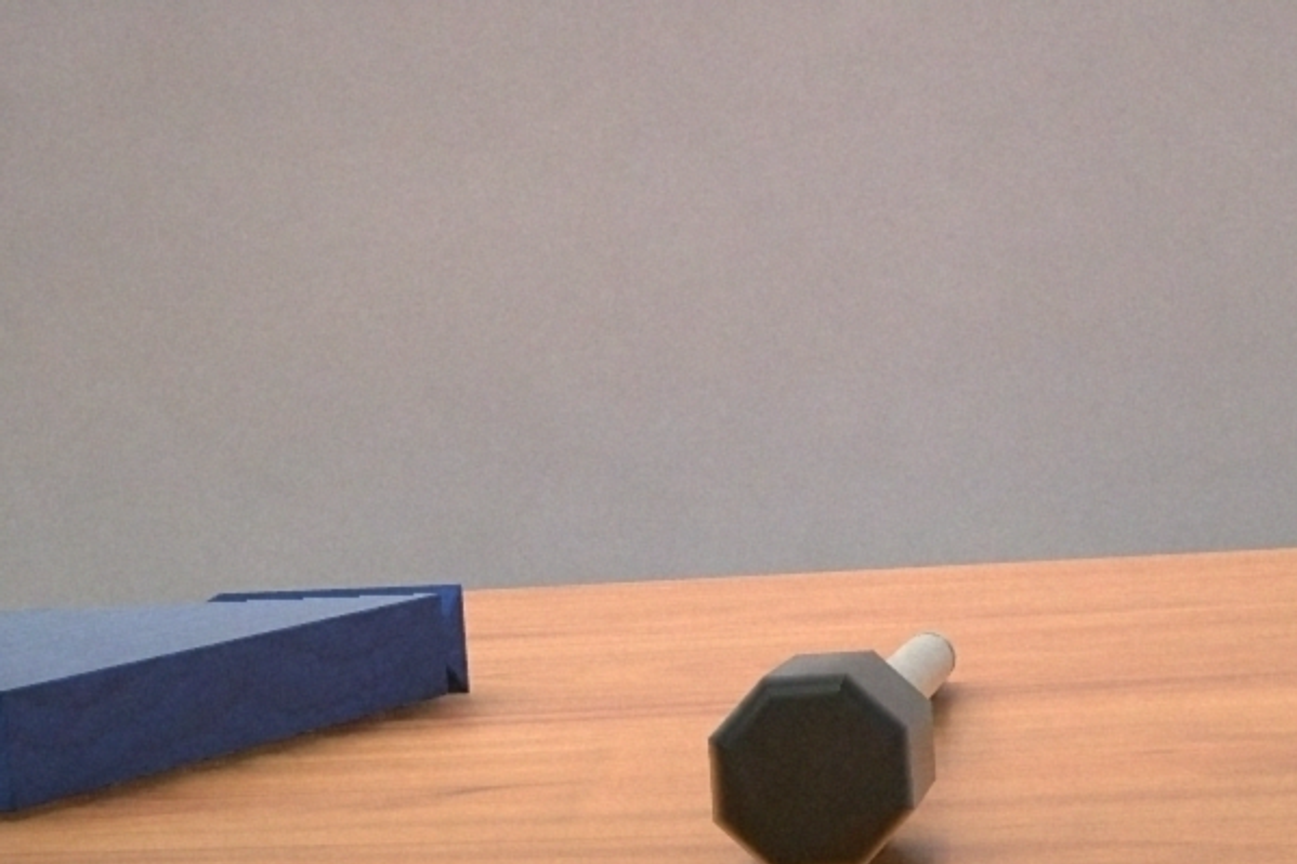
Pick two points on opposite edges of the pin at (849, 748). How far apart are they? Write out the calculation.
Physical size ≈ 1.6 cm
Endpoints: (766, 674), (916, 807)
Size in the image = √((916 - 766)² + (807 - 674)²) = 200 px
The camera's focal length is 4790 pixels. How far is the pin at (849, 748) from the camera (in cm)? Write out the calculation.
Depth = focal length × physical size / size in the image = 4790 × 1.6 / 200 = 38.3 cm
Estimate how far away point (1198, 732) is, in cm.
47.9
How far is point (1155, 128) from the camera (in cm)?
77.0
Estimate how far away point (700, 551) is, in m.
0.79
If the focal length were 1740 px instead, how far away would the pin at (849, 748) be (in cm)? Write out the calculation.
Depth = focal length × physical size / size in the image = 1740 × 1.6 / 200 = 13.9 cm
